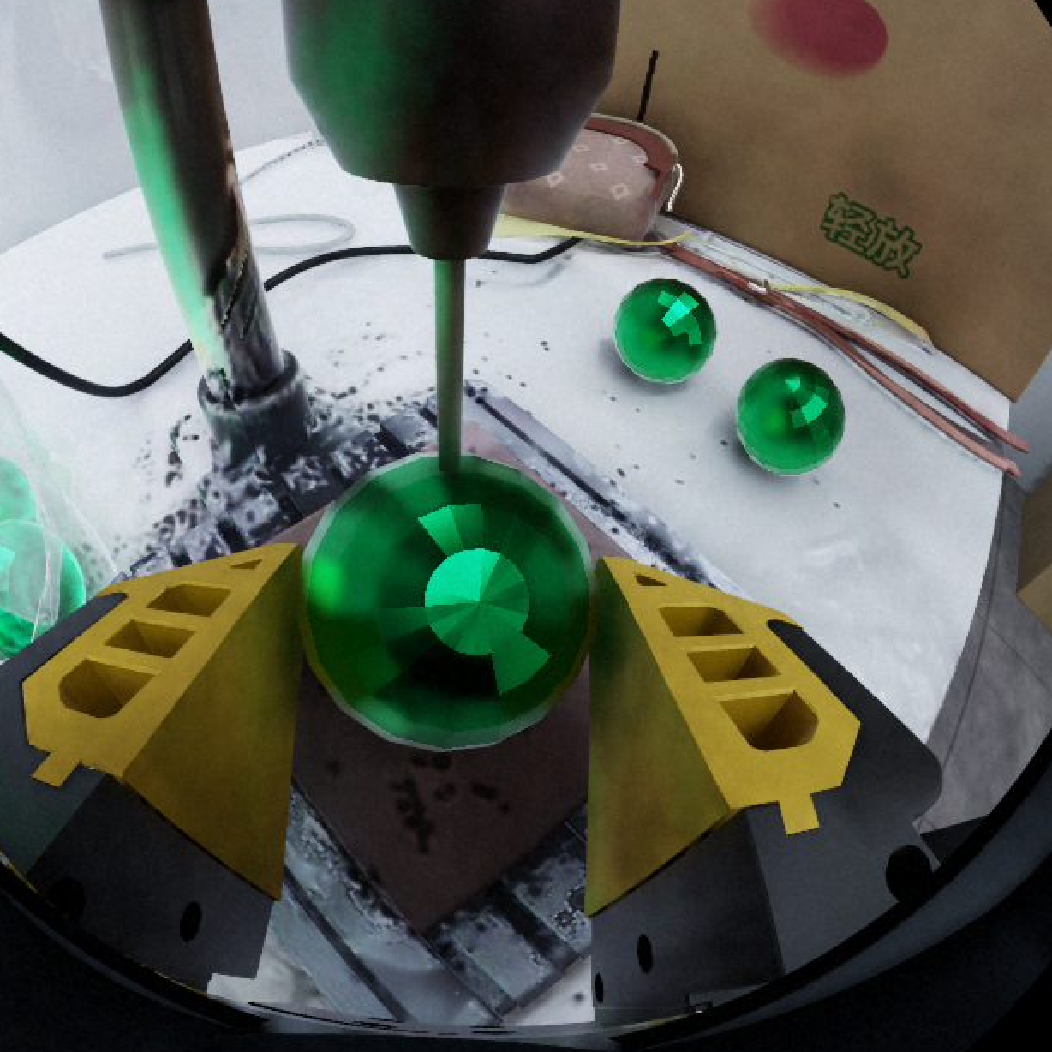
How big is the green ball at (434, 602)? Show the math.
Real size ≈ 4.4 cm
Edge pixels: (296, 602), (597, 602)
Size in the image = 597 − 296 = 301 px
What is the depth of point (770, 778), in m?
0.036
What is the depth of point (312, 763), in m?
0.112
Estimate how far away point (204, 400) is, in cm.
17.2
